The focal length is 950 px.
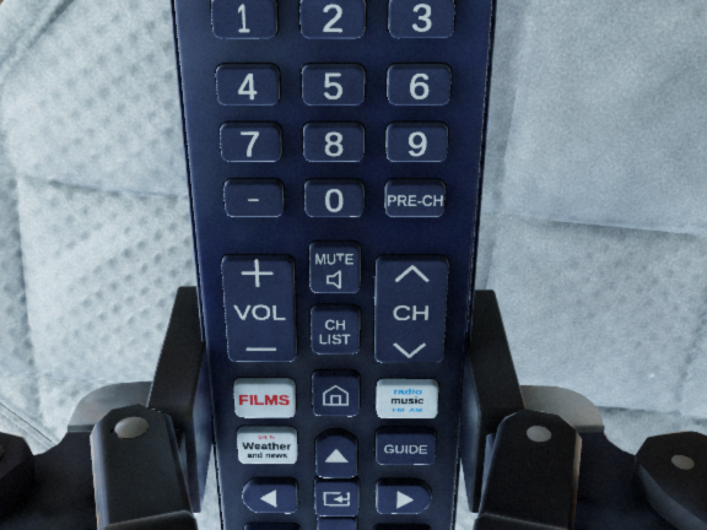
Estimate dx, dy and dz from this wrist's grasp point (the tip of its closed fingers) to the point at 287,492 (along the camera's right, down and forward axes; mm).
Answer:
(-8, 28, -12)

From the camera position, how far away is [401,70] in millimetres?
130

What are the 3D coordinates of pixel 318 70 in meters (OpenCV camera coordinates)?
(-0.005, -0.027, 0.130)

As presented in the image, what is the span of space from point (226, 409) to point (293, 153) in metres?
0.048

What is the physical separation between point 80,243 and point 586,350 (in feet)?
0.394

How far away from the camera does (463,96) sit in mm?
133

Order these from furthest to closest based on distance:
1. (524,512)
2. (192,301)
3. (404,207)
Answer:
(192,301)
(404,207)
(524,512)

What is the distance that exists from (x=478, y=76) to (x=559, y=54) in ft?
0.221

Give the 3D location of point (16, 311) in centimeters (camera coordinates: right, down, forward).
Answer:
(-8.0, 1.1, 22.3)

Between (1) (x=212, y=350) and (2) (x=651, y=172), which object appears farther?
(2) (x=651, y=172)

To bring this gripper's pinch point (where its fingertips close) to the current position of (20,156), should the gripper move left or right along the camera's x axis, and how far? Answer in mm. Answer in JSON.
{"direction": "left", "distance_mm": 69}

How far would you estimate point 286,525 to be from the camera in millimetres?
172

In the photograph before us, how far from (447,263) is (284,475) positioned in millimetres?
51

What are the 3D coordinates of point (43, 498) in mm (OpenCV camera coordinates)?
(-42, 32, 127)

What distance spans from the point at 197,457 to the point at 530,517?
2.09 inches

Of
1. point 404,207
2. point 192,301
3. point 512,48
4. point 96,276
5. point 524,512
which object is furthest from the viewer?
point 96,276

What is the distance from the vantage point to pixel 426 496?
0.167 m

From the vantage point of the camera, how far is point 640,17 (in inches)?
7.44

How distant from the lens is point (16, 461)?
0.125 metres

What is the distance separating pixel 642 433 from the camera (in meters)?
0.240

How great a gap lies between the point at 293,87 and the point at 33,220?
0.335 feet

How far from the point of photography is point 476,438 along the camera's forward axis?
0.143 m

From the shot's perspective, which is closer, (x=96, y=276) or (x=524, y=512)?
(x=524, y=512)

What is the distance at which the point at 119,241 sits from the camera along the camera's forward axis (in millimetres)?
212

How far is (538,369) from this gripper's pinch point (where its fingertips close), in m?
0.071

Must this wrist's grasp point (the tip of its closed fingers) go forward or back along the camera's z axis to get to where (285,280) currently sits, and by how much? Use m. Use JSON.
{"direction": "back", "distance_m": 0.033}

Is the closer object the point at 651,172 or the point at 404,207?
the point at 404,207
